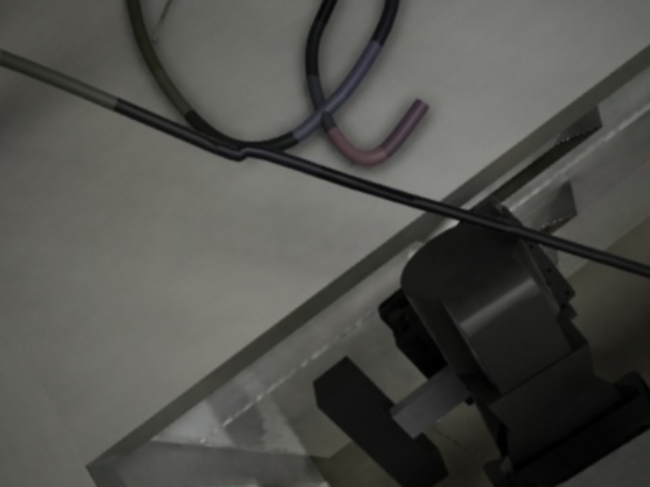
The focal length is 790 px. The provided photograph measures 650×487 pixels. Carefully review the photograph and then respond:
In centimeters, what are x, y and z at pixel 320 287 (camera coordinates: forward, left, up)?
(47.6, 0.2, -2.7)

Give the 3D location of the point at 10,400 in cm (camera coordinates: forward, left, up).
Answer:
(49.6, 19.4, -9.7)

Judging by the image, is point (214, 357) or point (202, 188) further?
point (202, 188)

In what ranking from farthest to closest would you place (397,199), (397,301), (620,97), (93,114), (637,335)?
(637,335) > (620,97) > (93,114) > (397,301) > (397,199)

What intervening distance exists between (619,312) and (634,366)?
93 mm

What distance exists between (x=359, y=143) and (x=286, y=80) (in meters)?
0.068

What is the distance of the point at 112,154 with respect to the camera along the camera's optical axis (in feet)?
1.742

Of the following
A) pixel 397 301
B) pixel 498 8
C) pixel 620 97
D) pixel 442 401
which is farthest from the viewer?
pixel 620 97

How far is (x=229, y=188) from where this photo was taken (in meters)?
0.506

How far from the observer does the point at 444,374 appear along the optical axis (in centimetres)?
43.4

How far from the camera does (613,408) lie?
0.343m

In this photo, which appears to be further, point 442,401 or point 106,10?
point 106,10

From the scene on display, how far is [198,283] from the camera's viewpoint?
49.3 cm

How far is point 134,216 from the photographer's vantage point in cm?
51.5

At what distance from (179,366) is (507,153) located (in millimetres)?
237

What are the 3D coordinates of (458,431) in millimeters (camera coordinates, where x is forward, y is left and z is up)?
(1316, -223, -315)

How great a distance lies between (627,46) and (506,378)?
0.259m

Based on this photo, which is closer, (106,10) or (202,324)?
(202,324)

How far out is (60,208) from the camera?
527 millimetres

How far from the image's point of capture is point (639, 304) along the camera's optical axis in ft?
4.309

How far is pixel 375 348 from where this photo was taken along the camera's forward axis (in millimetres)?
818

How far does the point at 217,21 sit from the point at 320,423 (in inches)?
22.46

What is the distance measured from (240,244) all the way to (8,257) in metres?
0.157
